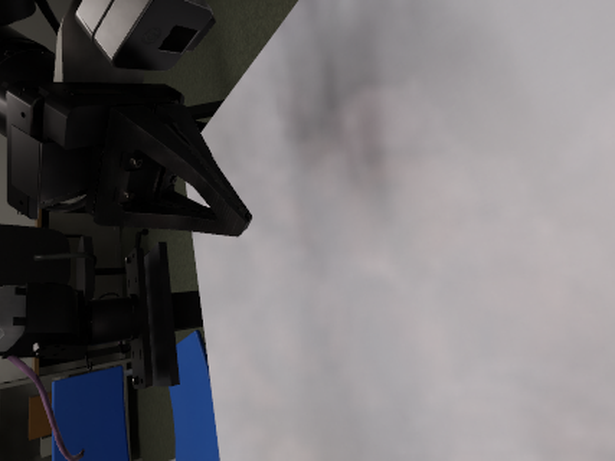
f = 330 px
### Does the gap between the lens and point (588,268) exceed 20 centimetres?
No

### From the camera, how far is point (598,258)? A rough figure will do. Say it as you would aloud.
Fourteen centimetres

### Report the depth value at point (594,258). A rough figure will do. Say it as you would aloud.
Fourteen centimetres

